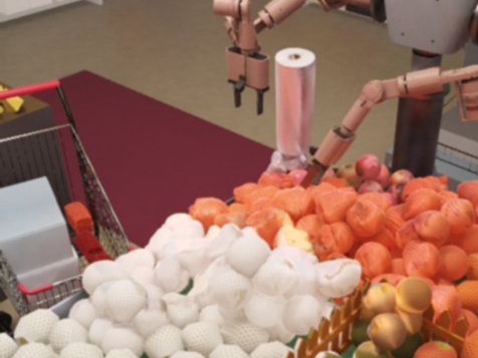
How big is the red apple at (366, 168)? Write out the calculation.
Real size ≈ 8.1 cm
Edges: (358, 177), (377, 158)
Size in the image = √((377 − 358)² + (177 − 158)²) = 27 px
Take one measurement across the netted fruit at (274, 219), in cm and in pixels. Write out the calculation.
Real size ≈ 8.7 cm
Edges: (257, 233), (285, 212)
Size in the image = √((285 − 257)² + (233 − 212)²) = 35 px
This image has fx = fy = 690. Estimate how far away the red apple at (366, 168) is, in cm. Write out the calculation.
Distance = focal length × real size / size in the image = 690 × 8.1 / 27 = 207.0 cm
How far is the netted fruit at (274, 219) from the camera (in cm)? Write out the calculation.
Distance = focal length × real size / size in the image = 690 × 8.7 / 35 = 171.5 cm
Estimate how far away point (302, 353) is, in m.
1.391
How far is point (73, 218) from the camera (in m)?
2.714
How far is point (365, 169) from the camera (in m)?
2.100
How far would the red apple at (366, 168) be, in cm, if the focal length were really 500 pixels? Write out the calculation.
Distance = focal length × real size / size in the image = 500 × 8.1 / 27 = 150.0 cm
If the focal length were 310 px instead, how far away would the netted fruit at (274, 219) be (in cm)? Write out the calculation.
Distance = focal length × real size / size in the image = 310 × 8.7 / 35 = 77.1 cm
